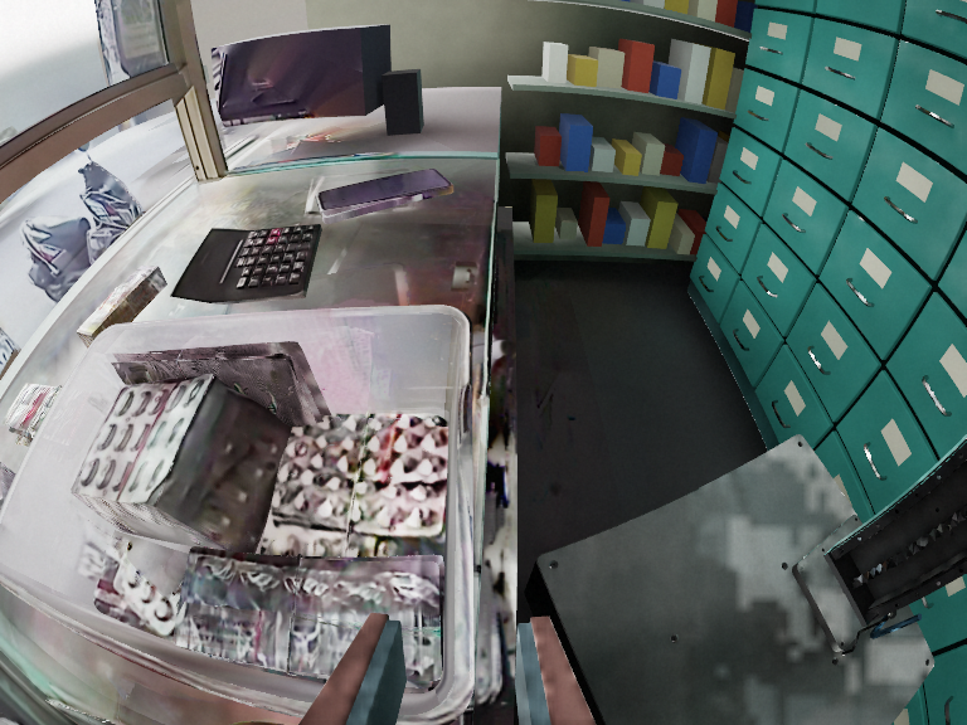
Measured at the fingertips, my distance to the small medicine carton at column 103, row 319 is 44.0 cm.
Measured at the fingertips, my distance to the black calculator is 42.4 cm.
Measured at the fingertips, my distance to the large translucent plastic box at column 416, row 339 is 14.1 cm.
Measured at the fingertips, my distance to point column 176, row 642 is 15.4 cm.
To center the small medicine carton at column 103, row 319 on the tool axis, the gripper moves 36.7 cm to the left and 11.5 cm up.
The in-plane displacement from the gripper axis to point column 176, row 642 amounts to 13.4 cm to the left and 5.9 cm down.
